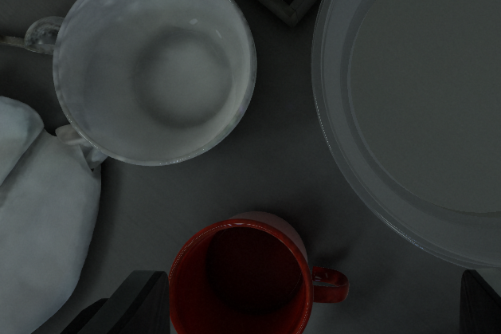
Q: Sideways and up-down adjustment to point the claw at the spot at 332,332?
A: Right by 1.9 cm, down by 14.0 cm
Q: Compute the displacement from the fingertips to the spot at 126,76 in the end-effector frame.
A: Left by 14.0 cm, up by 5.8 cm, forward by 25.8 cm
Q: how much further does the gripper need to advance to be level with the red mug at 248,270
A: 25.0 cm
